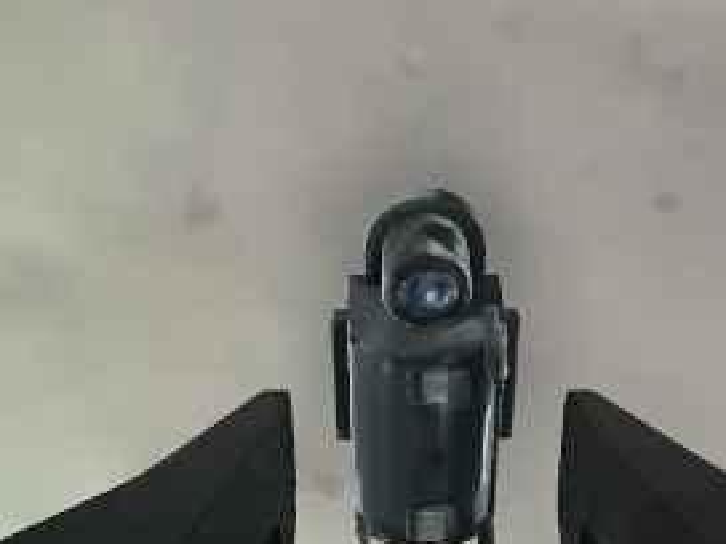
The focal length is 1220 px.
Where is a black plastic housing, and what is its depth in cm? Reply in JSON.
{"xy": [444, 436], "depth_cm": 11.8}
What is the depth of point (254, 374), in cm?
13.4
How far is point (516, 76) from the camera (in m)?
0.113
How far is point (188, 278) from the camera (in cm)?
12.6
